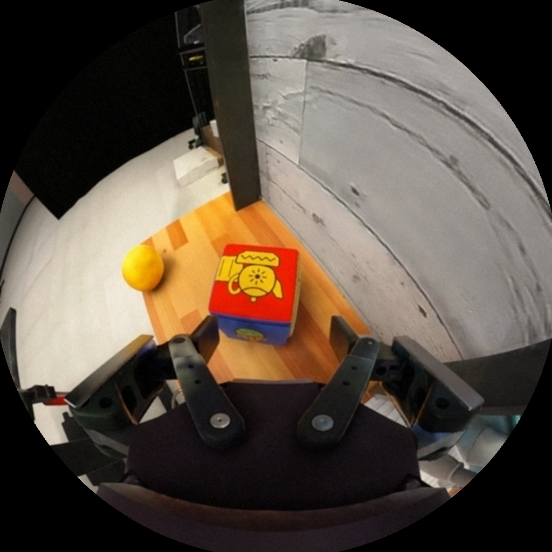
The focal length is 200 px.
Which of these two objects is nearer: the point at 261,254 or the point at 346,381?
the point at 346,381

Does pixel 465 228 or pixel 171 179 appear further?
pixel 171 179

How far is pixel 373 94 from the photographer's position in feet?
0.219

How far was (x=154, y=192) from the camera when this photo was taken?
121.3cm

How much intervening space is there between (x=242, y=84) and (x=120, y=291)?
118.3cm

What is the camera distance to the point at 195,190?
3.859 feet

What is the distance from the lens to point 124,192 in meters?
1.279

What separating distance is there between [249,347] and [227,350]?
0.027 meters

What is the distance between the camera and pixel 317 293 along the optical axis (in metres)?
0.248

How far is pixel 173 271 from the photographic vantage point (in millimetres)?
267

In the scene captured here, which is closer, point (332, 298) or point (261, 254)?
point (261, 254)

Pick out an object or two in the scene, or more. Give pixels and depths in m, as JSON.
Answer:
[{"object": "yellow fruit", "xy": [140, 276], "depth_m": 0.216}, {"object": "plush cube", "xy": [248, 283], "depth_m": 0.170}]

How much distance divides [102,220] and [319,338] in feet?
6.209

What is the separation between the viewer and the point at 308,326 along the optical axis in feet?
0.757

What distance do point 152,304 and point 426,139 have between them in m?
0.338

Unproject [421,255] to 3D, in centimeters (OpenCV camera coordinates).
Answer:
(10.0, -1.4, 10.7)

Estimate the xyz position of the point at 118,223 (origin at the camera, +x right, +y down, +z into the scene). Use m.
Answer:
(-1.196, -0.396, 1.110)

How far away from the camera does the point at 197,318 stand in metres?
0.238
